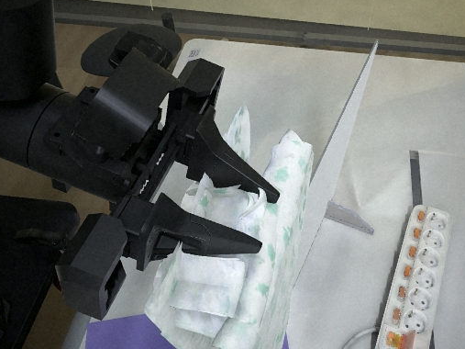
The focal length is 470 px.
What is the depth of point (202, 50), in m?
1.253
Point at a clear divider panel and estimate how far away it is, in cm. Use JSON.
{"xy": [348, 219], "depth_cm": 89.9}
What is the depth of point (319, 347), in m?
0.766
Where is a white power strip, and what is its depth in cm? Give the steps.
Location: (419, 276)
Edge pixels: (394, 275), (440, 286)
Apparent size = √((440 - 394)² + (286 - 275)²) = 47 px
Actual size ≈ 7.7 cm
Depth = focal length × actual size / apparent size = 470 × 7.7 / 47 = 77.0 cm
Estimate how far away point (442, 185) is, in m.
0.984
